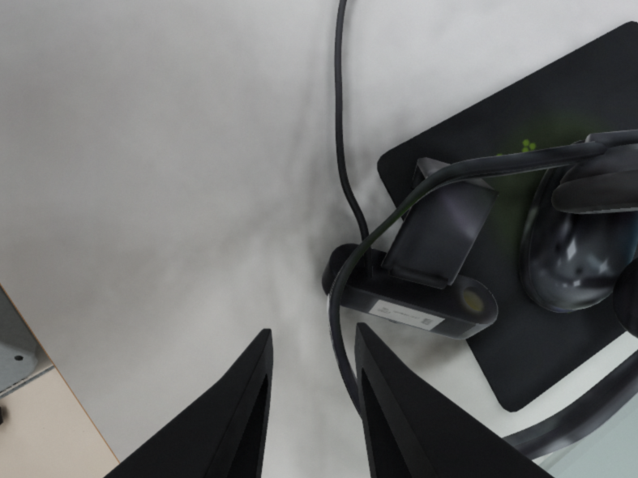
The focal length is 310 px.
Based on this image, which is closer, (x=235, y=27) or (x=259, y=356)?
(x=259, y=356)

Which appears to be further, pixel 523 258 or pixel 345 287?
pixel 523 258

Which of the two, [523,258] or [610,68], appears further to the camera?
[610,68]

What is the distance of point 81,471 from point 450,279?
3.729 ft

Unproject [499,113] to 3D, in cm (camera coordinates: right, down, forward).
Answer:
(11.5, -7.9, 19.7)

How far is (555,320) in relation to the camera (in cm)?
19.6

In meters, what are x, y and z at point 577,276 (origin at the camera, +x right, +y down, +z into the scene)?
(0.142, 0.021, 0.167)

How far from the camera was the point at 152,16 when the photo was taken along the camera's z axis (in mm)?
170

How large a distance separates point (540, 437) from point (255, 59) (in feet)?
0.795

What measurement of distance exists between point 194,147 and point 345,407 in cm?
17.0

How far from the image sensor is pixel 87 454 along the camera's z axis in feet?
2.670

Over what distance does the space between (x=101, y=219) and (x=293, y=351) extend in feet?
0.405

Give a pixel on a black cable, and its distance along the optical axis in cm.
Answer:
[337, 61], 16.7 cm

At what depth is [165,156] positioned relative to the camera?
16.8 cm

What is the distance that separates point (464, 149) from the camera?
192 millimetres

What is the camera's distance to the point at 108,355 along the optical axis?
0.519 feet

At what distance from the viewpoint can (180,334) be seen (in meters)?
0.164

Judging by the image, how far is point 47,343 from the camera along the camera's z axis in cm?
15.4
